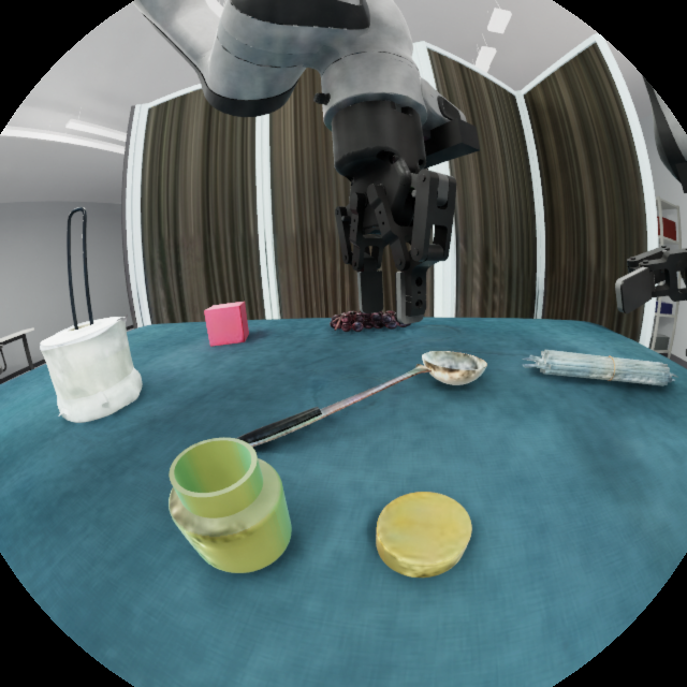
**Question:** What's the range from the camera to the paper towel roll @ <113, 381>? Tell me briefly.
**Answer:** Somewhere near 0.247 m.

**Question:** What's the range from the camera to the spot at <395, 188>? Tell me briefly.
**Answer:** Somewhere near 0.168 m.

**Question:** What's the range from the camera to the green jar @ <213, 485>? Tell me briefly.
**Answer:** Somewhere near 0.124 m.

**Question:** What's the range from the camera to the ladle @ <447, 369>? Tell me briefly.
**Answer:** Somewhere near 0.255 m.

**Question:** What's the range from the camera to the spot at <258, 442>? Tell me briefly.
**Answer:** Somewhere near 0.193 m.

